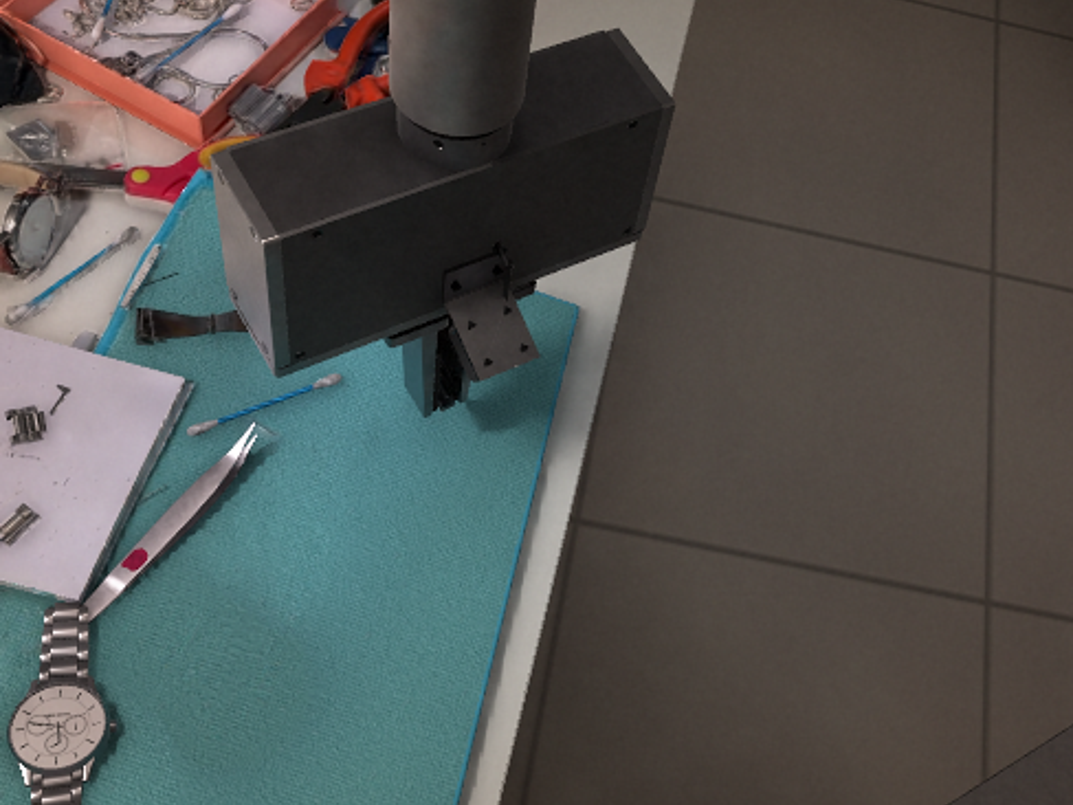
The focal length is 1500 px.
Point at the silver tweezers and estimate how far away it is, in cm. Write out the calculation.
Pixel: (170, 526)
Edges: (87, 609), (252, 444)
Apparent size = √((252 − 87)² + (609 − 444)²) = 233 px
Real size ≈ 10.1 cm
Distance from the camera = focal length × real size / apparent size = 1500 × 10.1 / 233 = 65.0 cm
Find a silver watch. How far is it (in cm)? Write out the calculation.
Pixel: (36, 735)
Edges: (8, 720), (105, 749)
Apparent size = √((105 − 8)² + (749 − 720)²) = 101 px
Real size ≈ 4.0 cm
Distance from the camera = focal length × real size / apparent size = 1500 × 4.0 / 101 = 59.4 cm
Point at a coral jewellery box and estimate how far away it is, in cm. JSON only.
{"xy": [286, 40], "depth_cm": 81.3}
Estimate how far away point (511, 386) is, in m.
0.741
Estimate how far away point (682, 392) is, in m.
1.663
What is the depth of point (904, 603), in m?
1.579
